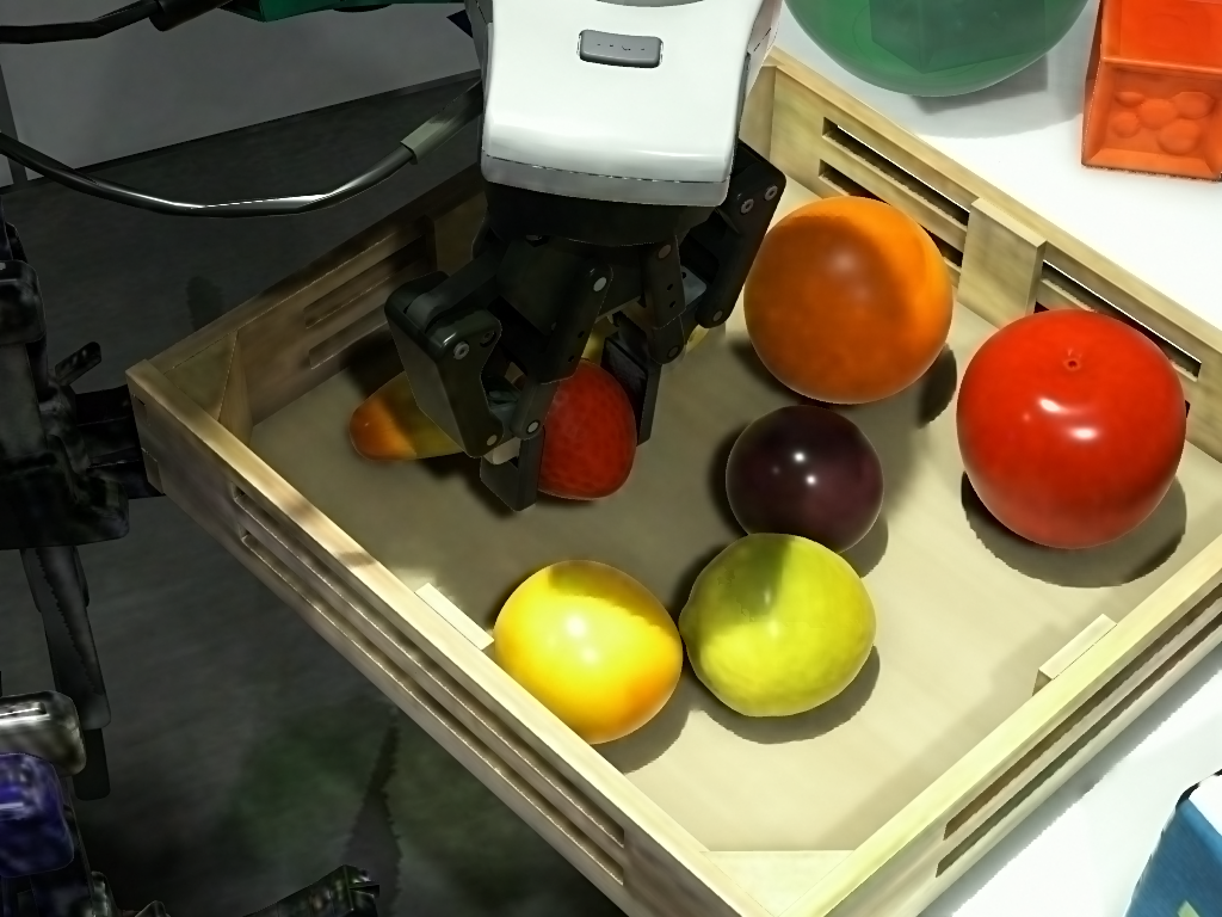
How broad is the red toy fruit at column 1026, row 428 in centimeters? Answer: Probably around 7.2 cm.
Tell me how far it is between the red toy fruit at column 1026, row 428 and the orange ball at column 814, row 303. Use centimeters. Answer: Looks like 8.9 cm.
